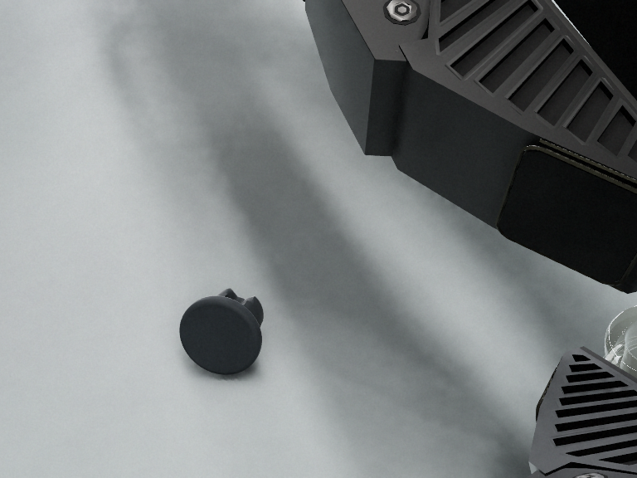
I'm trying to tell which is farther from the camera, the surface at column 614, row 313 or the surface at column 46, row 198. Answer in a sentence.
I think the surface at column 46, row 198.
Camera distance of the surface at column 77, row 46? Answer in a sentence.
I'd say 14.2 in.
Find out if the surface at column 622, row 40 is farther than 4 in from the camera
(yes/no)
yes
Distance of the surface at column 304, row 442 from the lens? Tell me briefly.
Around 8.0 in.
